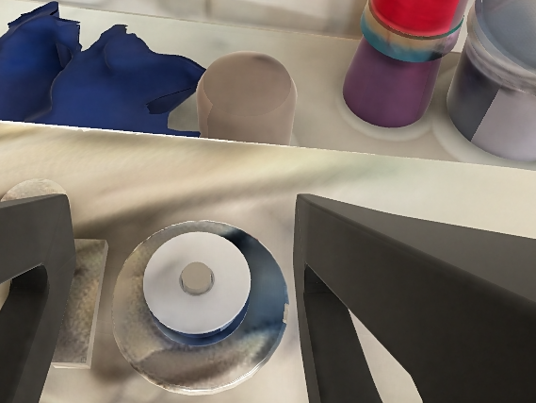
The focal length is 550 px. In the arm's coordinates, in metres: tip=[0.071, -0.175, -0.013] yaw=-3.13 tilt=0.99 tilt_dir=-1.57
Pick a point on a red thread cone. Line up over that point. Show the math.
Red thread cone: pixel (421, 16)
Where the gripper would land: (188, 257)
Error right in the image ≈ 0.126 m
Error up in the image ≈ 0.218 m
Image right, in the arm's axes = (cos(yaw), sin(yaw)) = (cos(-3.13), sin(-3.13)) = (-1.000, -0.012)
Image up, in the arm's axes = (-sin(yaw), cos(yaw)) = (0.012, -1.000)
Move = error right · image right + error up · image up = 0.126 · (-1.000, -0.012) + 0.218 · (0.012, -1.000) = (-0.123, -0.220) m
Target = tip + move = (0.071, -0.175) + (-0.123, -0.220) = (-0.052, -0.395) m
Distance to move = √((-0.123)² + (-0.220)²) = 0.252 m
Lined up already (within 0.02 m)? 0.252 ≥ 0.02, so no
